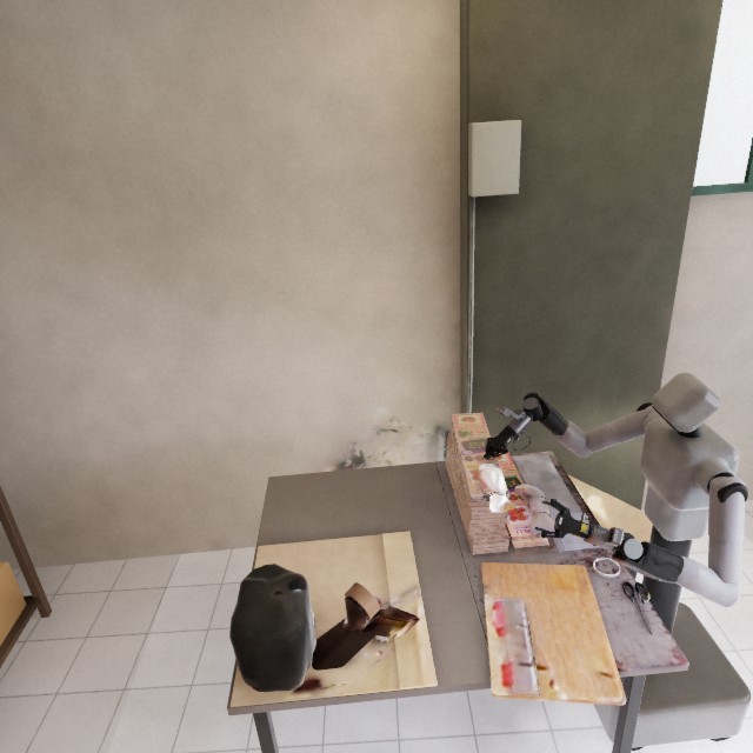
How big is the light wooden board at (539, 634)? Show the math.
Real size ~ 34.8 cm
Endpoints: (487, 639), (605, 629)
Apparent size = sqrt((605 - 487)**2 + (639 - 629)**2) = 118 px
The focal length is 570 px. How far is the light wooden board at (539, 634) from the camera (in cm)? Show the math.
Distance = focal length * real size / apparent size = 570 * 34.8 / 118 = 168.1 cm
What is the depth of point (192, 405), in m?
2.954
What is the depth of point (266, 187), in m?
2.535
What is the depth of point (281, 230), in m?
2.616
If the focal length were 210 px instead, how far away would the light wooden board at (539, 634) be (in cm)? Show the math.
Distance = focal length * real size / apparent size = 210 * 34.8 / 118 = 61.9 cm
